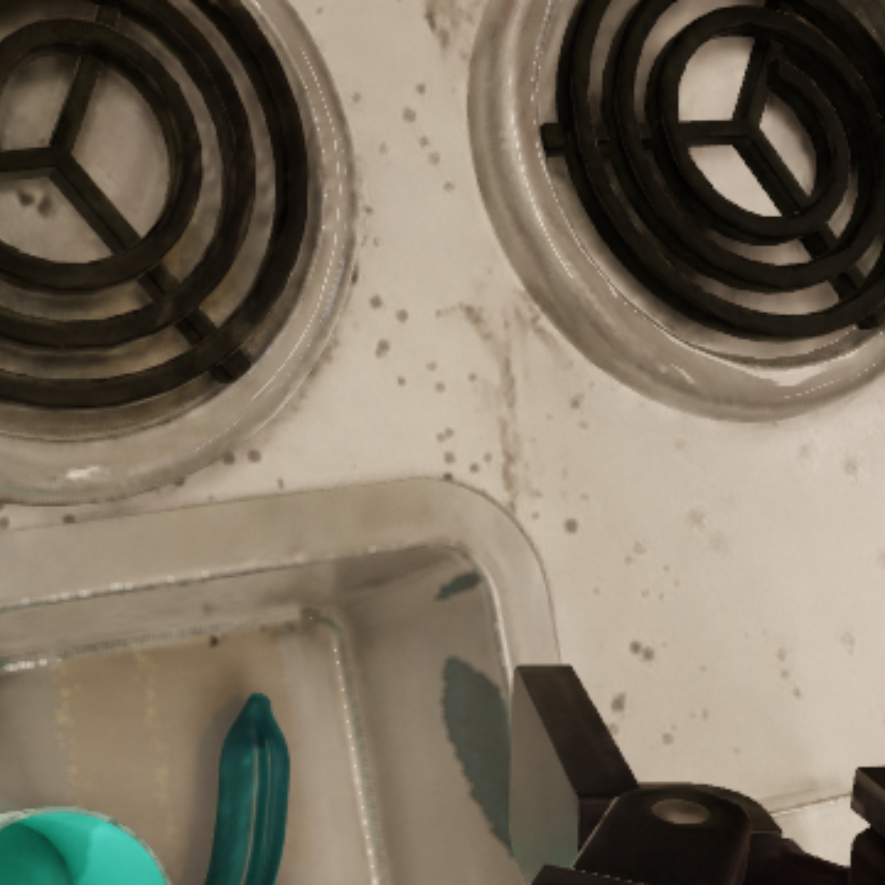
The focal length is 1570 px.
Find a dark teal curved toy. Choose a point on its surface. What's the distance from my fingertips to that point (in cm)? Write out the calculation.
Where the fingertips would meet: pixel (244, 716), depth ≈ 18.1 cm
Dark teal curved toy: pixel (247, 787), depth ≈ 36.7 cm
Ahead = object depth − fingertip depth = 36.7 − 18.1 = 18.6 cm
Right of the fingertips ≈ -0.3 cm
Down from the fingertips ≈ 4.9 cm
Total distance = √(ahead² + right² + down²) = √(18.6² + (-0.3)² + 4.9²) = 19.2 cm
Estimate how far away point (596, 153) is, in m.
0.348
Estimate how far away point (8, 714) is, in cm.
36.7
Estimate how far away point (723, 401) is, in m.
0.360
